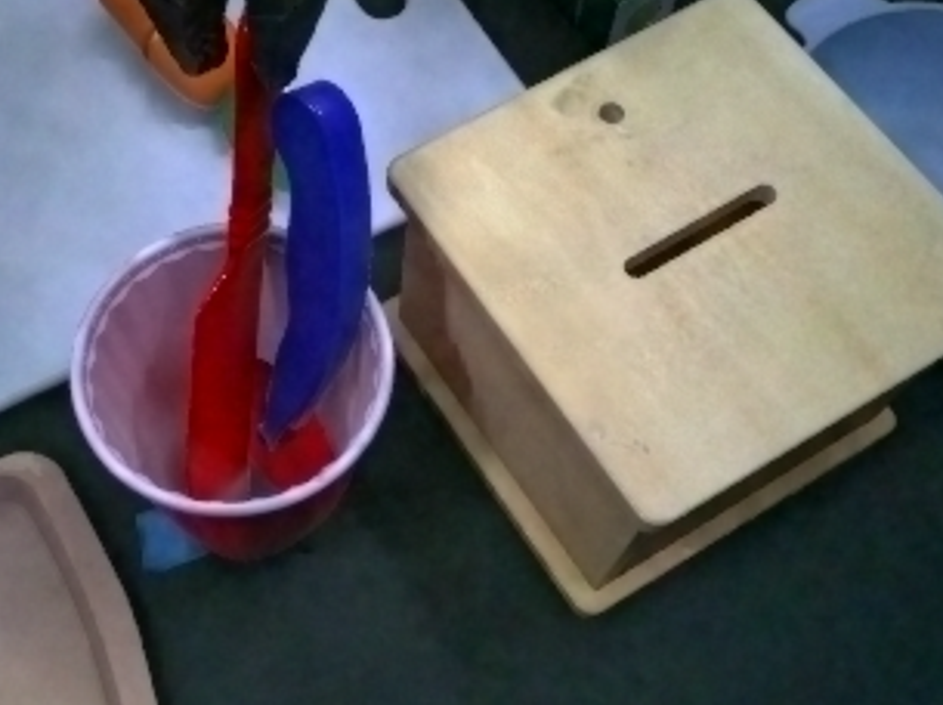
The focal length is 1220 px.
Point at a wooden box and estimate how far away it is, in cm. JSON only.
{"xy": [607, 388], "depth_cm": 37.2}
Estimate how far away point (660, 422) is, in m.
0.367
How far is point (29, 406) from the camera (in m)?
0.492
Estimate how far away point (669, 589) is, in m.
0.458
